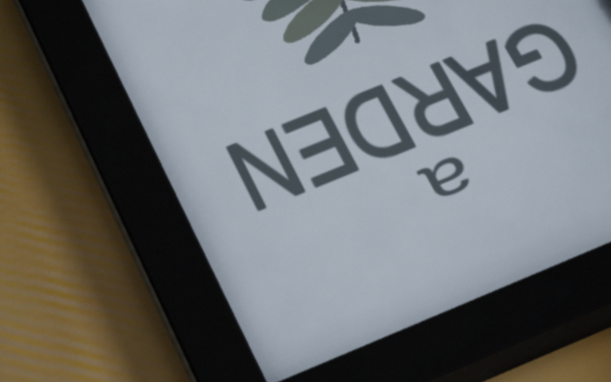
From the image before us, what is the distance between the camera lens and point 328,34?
0.607 meters

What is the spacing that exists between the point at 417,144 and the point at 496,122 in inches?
0.81

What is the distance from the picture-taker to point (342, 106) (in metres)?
0.596

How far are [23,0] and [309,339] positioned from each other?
0.121m

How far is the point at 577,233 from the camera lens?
22.65 inches

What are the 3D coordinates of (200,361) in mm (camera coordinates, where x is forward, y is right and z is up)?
(558, -25, -40)

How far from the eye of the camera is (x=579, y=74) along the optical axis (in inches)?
23.53

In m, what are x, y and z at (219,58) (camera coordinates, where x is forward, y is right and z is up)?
(0.605, -0.022, 0.034)

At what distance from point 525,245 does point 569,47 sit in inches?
2.28

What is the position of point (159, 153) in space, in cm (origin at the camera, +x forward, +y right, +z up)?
(59.2, -3.6, 0.9)

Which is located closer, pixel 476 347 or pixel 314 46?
pixel 476 347

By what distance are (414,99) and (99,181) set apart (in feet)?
0.267

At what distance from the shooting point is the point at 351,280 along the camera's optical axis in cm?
57.2

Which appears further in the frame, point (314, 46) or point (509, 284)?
point (314, 46)

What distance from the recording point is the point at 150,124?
1.955 ft

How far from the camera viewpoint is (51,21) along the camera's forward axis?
608 mm

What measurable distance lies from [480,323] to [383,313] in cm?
2.4

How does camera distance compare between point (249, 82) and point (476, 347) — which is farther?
point (249, 82)

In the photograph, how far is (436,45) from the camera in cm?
60.4

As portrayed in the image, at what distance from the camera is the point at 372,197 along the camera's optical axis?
583 mm

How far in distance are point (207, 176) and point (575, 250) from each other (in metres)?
0.092
